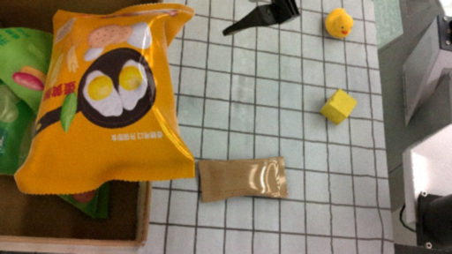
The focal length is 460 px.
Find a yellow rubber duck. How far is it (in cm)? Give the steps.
Location: (340, 25)
Edges: (329, 33), (347, 15)
Size in the image = sqrt((347 - 329)**2 + (33 - 15)**2) = 25 px
Actual size ~ 4.2 cm
Distance = focal length * actual size / size in the image = 460 * 4.2 / 25 = 77.3 cm
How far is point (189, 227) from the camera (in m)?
0.620
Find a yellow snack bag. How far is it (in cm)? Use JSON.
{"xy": [94, 79], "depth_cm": 43.3}
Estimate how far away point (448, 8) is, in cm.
95.6
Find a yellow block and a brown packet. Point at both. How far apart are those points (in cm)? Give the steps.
Yellow block: at (344, 101), depth ~ 70.6 cm
Brown packet: at (220, 184), depth ~ 63.7 cm
Difference in the image plane ~ 22.3 cm
Depth difference = 70.6 - 63.7 = 6.9 cm
Straight-line distance = sqrt(difference in the image plane**2 + depth difference**2) = sqrt(22.3**2 + 6.9**2) = 23.3 cm
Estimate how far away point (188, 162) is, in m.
0.420
